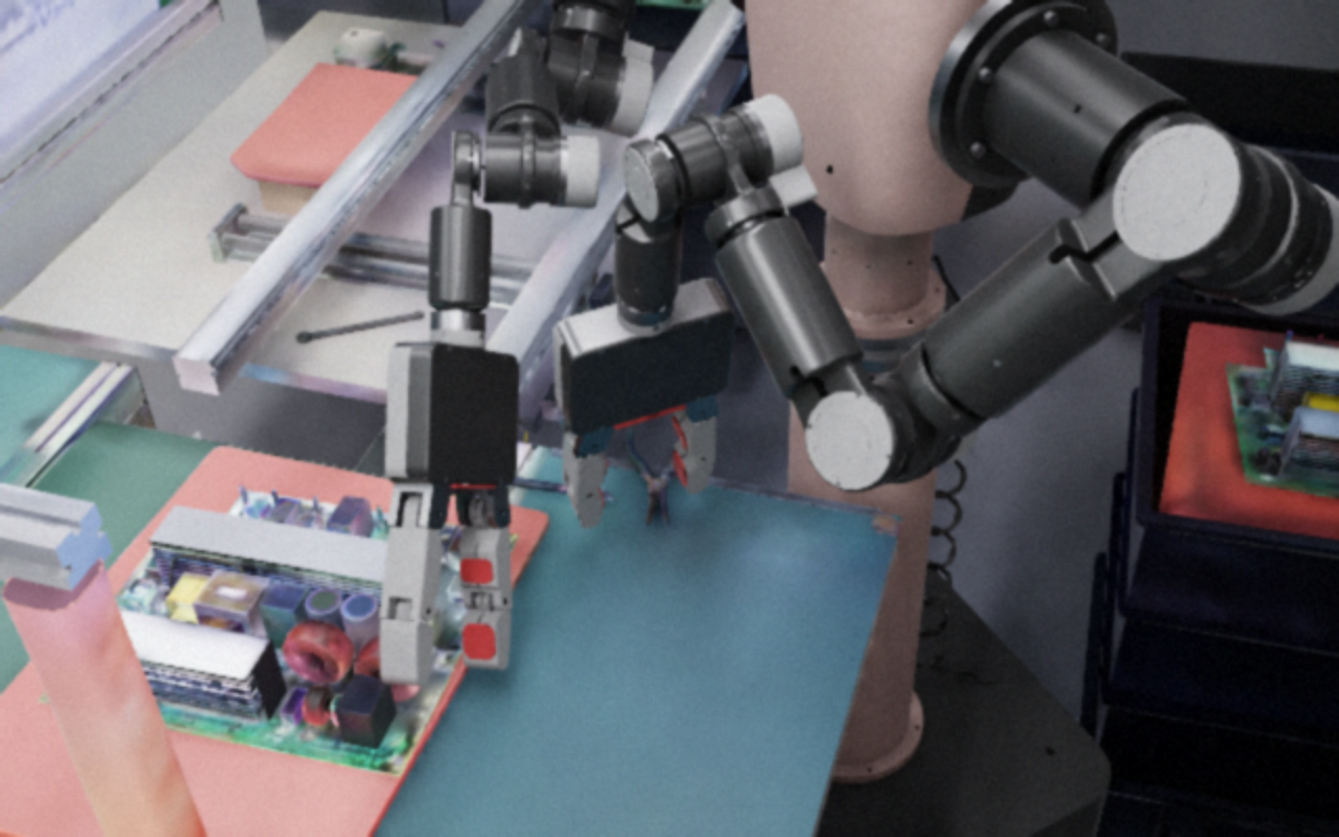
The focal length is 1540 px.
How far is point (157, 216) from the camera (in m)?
2.123
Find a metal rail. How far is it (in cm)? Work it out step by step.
Location: (222, 329)
Edge pixels: (334, 171), (374, 204)
Size in the image = √((374 − 334)² + (204 − 171)²) = 52 px
True size ≈ 6.5 cm
Distance from the camera = focal length × true size ÷ size in the image = 1540 × 6.5 ÷ 52 = 192.5 cm
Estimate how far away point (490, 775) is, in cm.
128.7
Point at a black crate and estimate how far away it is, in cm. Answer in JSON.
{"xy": [1308, 668], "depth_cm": 174.2}
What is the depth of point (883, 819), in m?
1.788
